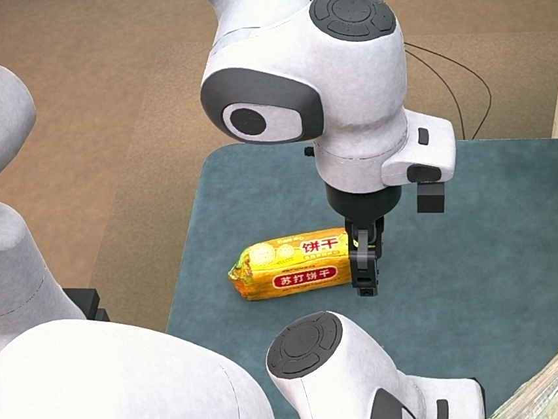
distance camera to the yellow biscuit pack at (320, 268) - 116 centimetres
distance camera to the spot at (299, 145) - 138 centimetres
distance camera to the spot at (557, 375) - 101 centimetres
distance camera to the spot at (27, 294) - 103 centimetres
